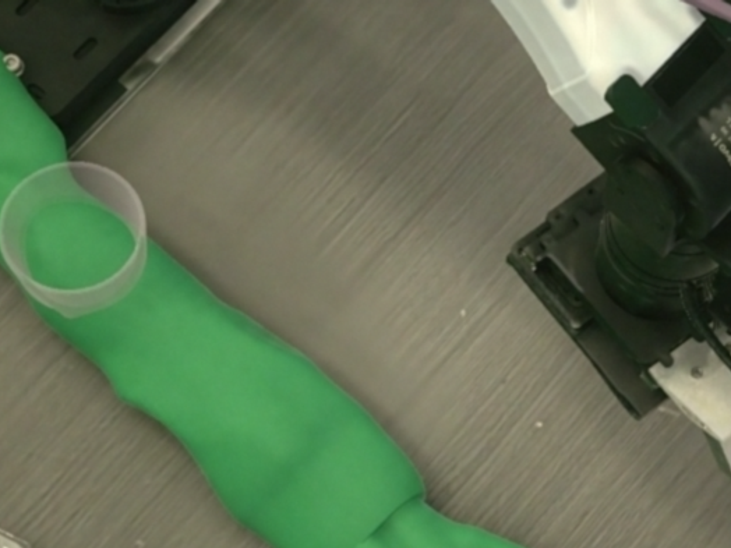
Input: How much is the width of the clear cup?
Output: 0.07 m
